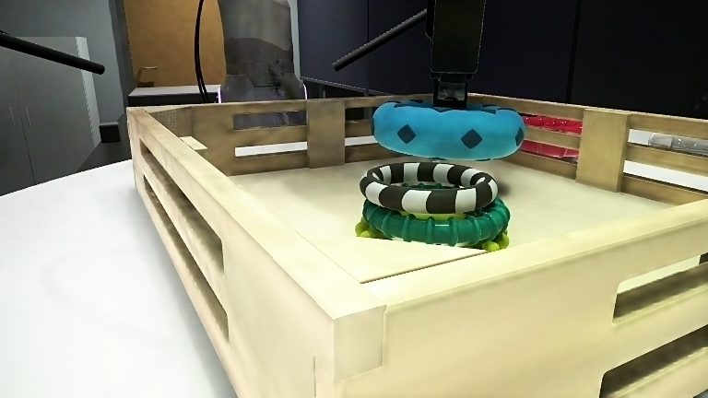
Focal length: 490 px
the blue ring at (472, 134) vs the spot at pixel (427, 268) closest = the spot at pixel (427, 268)
depth reading for the spot at pixel (273, 169) = 0.370 m
Euclidean distance the blue ring at (472, 134) to the spot at pixel (427, 268) = 0.201 m
